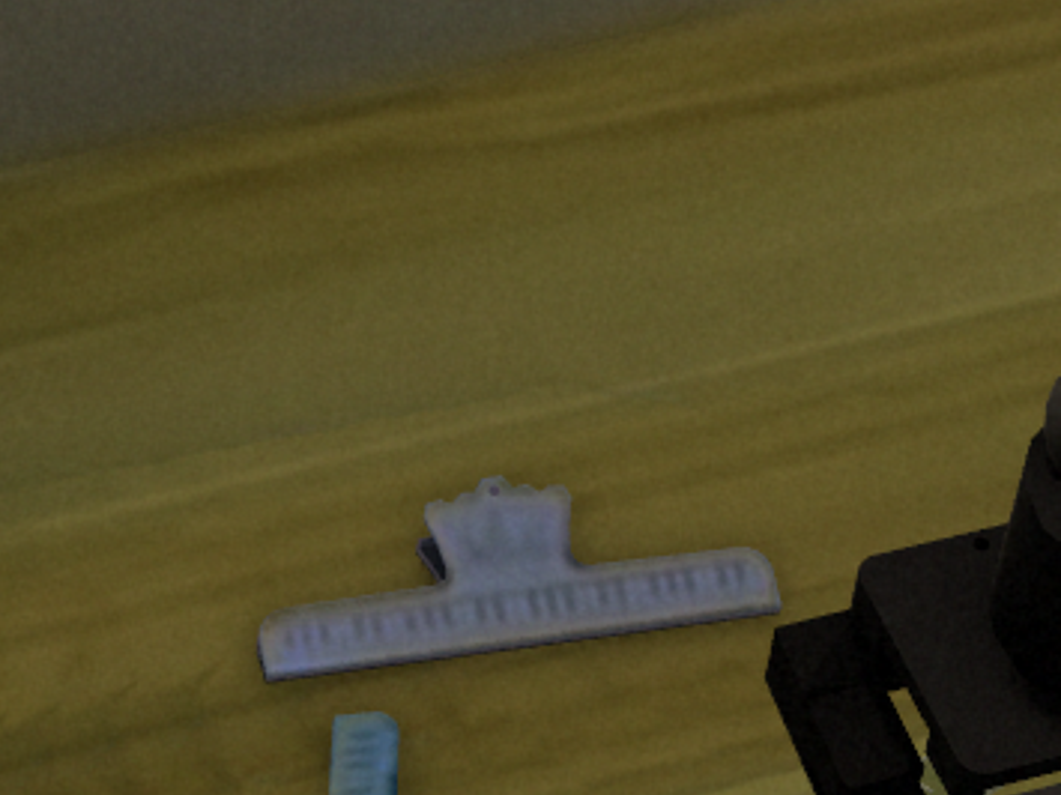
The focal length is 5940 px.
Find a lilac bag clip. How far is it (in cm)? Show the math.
Location: (488, 542)
Edges: (498, 475), (522, 648)
Apparent span = sqrt((522 - 498)**2 + (648 - 475)**2) = 175 px
Physical span ~ 4.9 cm
Depth = focal length * physical span / apparent span = 5940 * 4.9 / 175 = 166.3 cm
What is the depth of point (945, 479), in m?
1.663
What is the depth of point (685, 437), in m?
1.664
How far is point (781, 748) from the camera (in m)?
1.596
